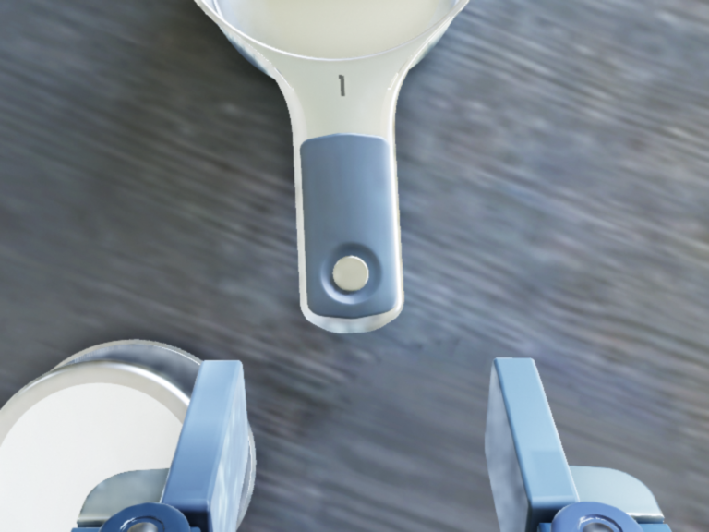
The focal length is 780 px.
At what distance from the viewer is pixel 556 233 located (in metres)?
0.238

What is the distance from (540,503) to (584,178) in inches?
5.97

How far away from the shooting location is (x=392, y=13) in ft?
0.783

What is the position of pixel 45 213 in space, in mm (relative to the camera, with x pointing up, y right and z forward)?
(16, -93, 236)

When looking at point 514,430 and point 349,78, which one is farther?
point 349,78

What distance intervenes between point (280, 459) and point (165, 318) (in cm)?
5.5

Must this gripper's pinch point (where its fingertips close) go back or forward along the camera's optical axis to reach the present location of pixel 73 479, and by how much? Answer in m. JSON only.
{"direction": "forward", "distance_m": 0.053}

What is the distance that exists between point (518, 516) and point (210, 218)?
0.149 metres

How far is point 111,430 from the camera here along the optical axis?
20.0 cm

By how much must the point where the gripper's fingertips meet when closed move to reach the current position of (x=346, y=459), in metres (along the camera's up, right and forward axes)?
(-0.033, -0.005, 0.089)

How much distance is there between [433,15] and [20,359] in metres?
0.162

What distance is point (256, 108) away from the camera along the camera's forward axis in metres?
0.238

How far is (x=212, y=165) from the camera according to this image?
238 mm

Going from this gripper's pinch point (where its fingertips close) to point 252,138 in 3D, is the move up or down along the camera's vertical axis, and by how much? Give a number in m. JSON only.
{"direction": "up", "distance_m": 0.064}

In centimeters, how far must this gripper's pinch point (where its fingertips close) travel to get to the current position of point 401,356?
9.1

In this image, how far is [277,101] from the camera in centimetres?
23.9

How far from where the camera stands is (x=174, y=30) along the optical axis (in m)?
0.239

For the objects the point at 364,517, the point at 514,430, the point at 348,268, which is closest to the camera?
the point at 514,430

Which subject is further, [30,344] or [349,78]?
[30,344]

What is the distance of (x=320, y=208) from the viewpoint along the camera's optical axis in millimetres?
190

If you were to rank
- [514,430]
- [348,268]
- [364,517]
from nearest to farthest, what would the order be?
1. [514,430]
2. [348,268]
3. [364,517]

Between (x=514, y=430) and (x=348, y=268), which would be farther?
(x=348, y=268)

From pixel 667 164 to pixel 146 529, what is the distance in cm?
19.7

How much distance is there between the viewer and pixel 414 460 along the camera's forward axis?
0.235 metres

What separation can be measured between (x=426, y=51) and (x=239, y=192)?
0.069m

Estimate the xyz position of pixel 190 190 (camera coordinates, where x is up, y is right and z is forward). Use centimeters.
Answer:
(2.3, -5.0, 23.7)

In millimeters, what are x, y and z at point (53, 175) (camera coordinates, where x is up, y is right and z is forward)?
(27, -91, 237)
